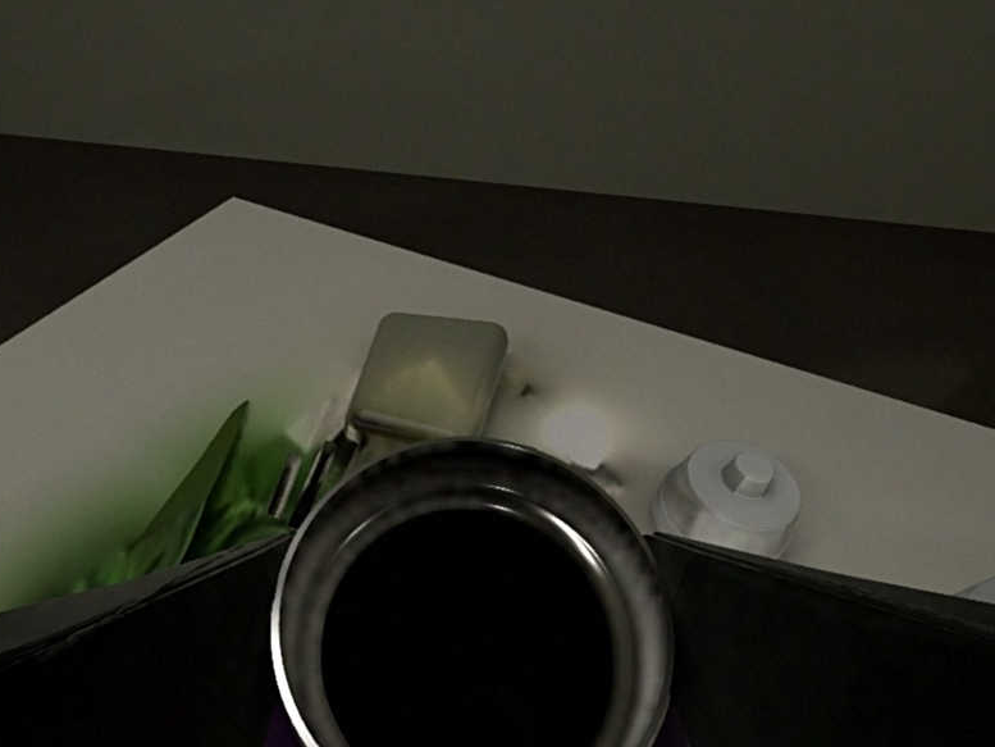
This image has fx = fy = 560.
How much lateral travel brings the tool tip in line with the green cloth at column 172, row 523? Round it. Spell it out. Twenty-three centimetres to the left
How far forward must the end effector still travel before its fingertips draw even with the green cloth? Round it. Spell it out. Twenty-six centimetres
